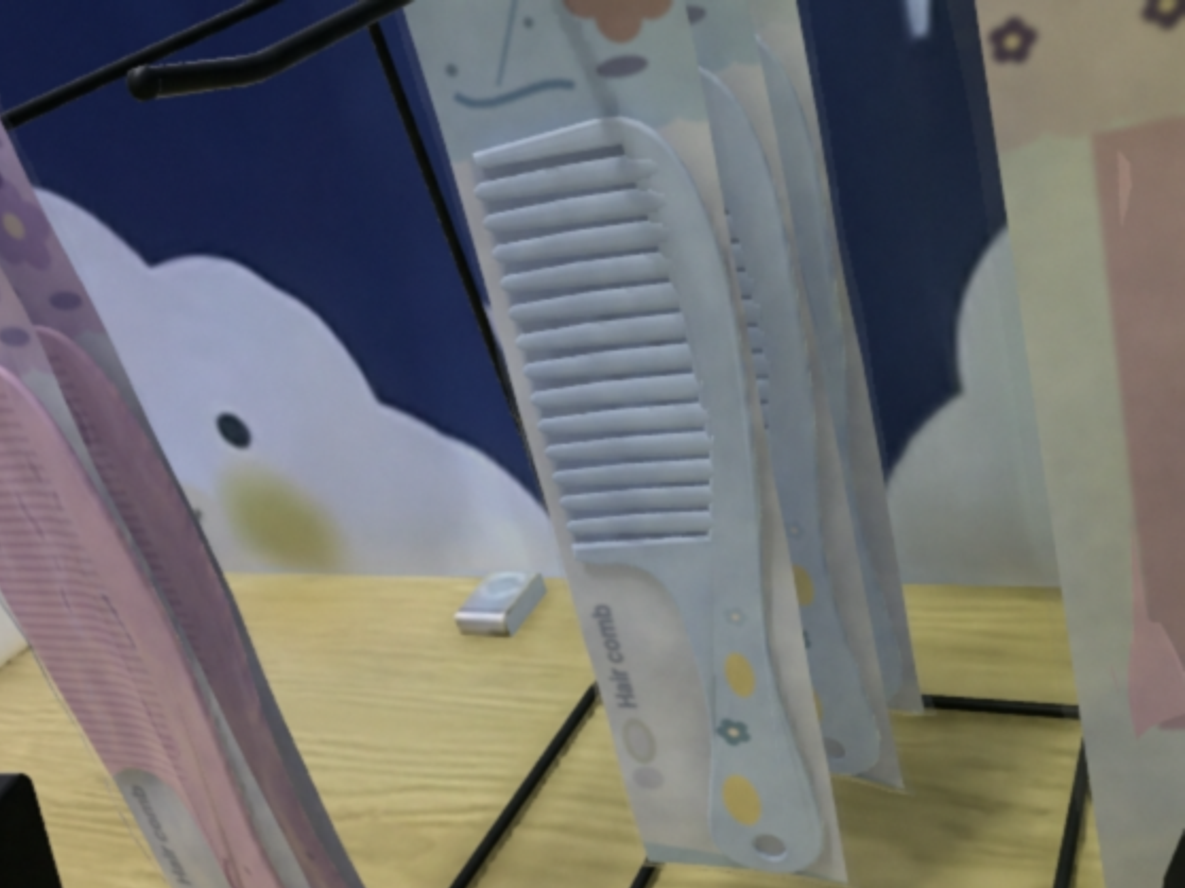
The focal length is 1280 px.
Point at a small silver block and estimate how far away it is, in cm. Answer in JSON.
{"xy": [504, 591], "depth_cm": 57.4}
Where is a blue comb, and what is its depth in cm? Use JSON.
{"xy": [693, 668], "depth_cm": 32.6}
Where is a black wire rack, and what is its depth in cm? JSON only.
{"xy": [332, 32], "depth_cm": 19.0}
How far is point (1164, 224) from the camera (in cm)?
17.1
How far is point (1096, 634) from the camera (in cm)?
20.6
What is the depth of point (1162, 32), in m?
0.160
